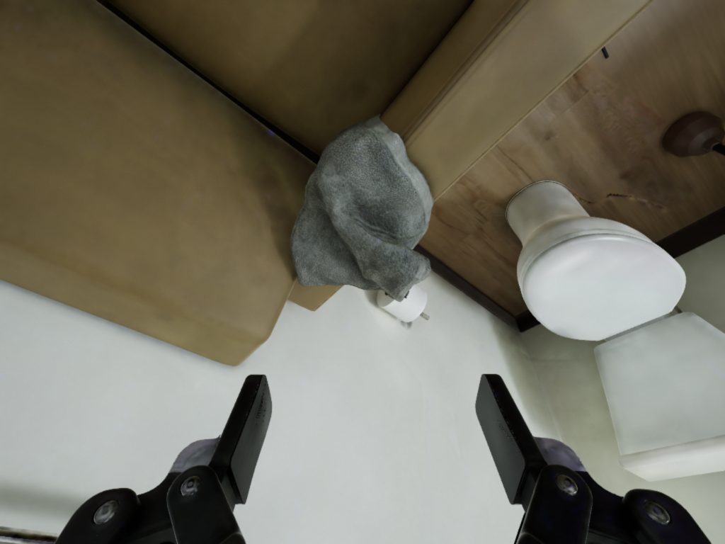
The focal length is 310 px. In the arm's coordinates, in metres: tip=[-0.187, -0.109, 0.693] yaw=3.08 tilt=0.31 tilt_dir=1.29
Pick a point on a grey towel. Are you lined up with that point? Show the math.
Grey towel: at (365, 244)
Going straight down, the gripper lands at: (387, 80)
Error right in the picture ≈ -0.019 m
Error up in the picture ≈ -0.136 m
Picture right, in the arm's axes = (cos(yaw), sin(yaw)) = (cos(3.08), sin(3.08)) = (-0.998, 0.062)
Picture up, in the arm's axes = (-sin(yaw), cos(yaw)) = (-0.062, -0.998)
Move = error right · picture right + error up · picture up = -0.019 · (-0.998, 0.062) + (-0.136) · (-0.062, -0.998) = (0.027, 0.135) m
New position = tip + move = (-0.187, -0.109) + (0.027, 0.135) = (-0.160, 0.026) m
Distance to move = √(0.027² + 0.135²) = 0.138 m
Lined up (within 0.02 m)? 0.138 ≥ 0.02, so no
